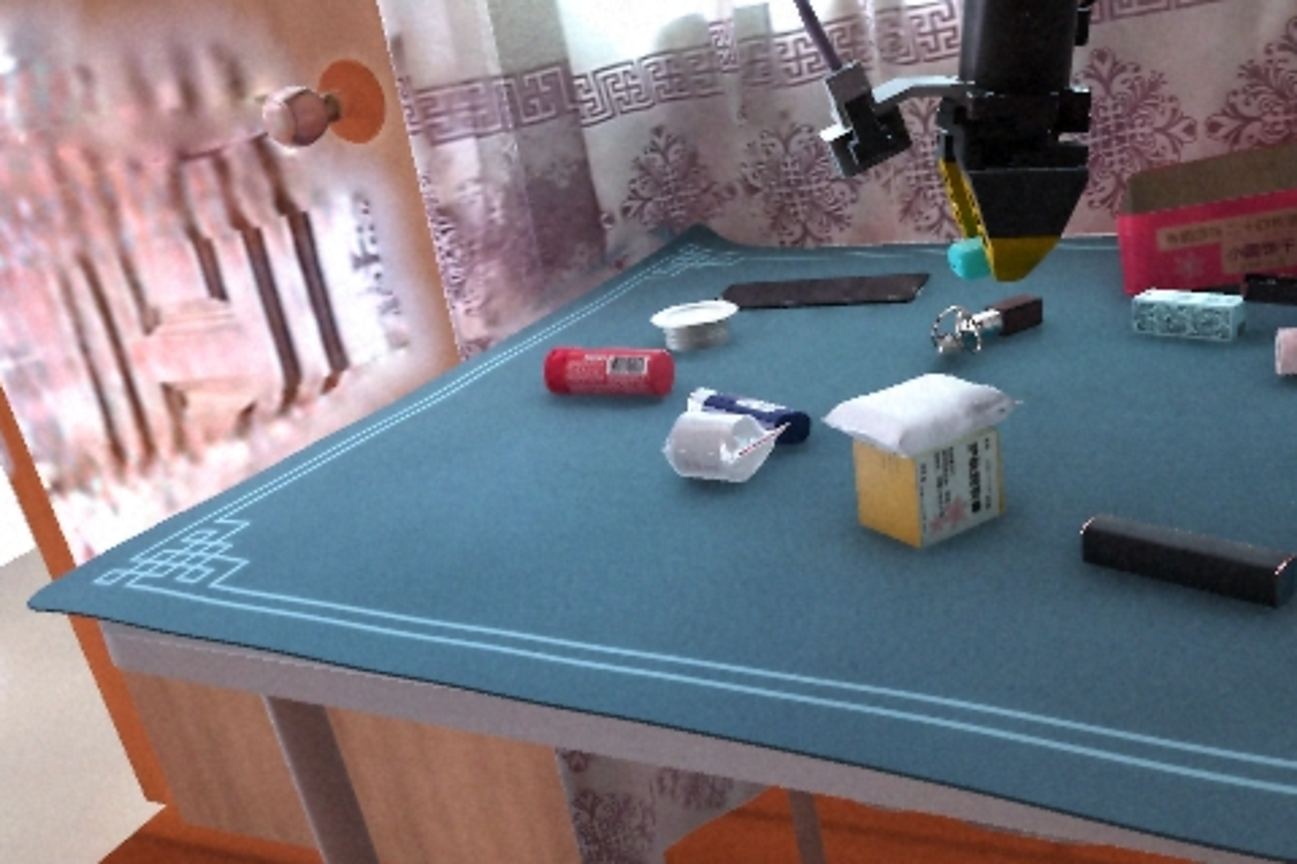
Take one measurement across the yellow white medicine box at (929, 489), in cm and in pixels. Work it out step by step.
Physical size ≈ 6.7 cm
Endpoints: (858, 497), (1001, 482)
Size in the image = √((1001 - 858)² + (497 - 482)²) = 144 px
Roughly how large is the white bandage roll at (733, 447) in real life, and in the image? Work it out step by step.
Physical size ≈ 5.9 cm
Endpoints: (666, 440), (771, 451)
Size in the image = √((771 - 666)² + (451 - 440)²) = 106 px
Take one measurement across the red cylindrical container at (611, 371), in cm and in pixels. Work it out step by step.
Physical size ≈ 7.9 cm
Endpoints: (563, 371), (673, 371)
Size in the image = 673 - 563 = 110 px
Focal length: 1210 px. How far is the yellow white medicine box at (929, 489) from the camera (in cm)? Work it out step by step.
Distance from the camera = focal length · physical size / size in the image = 1210 · 6.7 / 144 = 56.3 cm
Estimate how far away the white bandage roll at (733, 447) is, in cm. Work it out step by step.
Distance from the camera = focal length · physical size / size in the image = 1210 · 5.9 / 106 = 67.3 cm
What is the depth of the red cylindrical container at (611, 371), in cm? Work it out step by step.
Distance from the camera = focal length · physical size / size in the image = 1210 · 7.9 / 110 = 86.9 cm
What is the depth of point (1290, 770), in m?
0.384
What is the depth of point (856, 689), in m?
0.466
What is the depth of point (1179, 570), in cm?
49.7
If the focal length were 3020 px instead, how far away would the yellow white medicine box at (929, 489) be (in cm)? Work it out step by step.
Distance from the camera = focal length · physical size / size in the image = 3020 · 6.7 / 144 = 140.5 cm
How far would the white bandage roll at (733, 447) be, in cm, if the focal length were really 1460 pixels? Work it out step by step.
Distance from the camera = focal length · physical size / size in the image = 1460 · 5.9 / 106 = 81.3 cm
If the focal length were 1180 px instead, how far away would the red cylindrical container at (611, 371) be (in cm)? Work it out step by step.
Distance from the camera = focal length · physical size / size in the image = 1180 · 7.9 / 110 = 84.7 cm
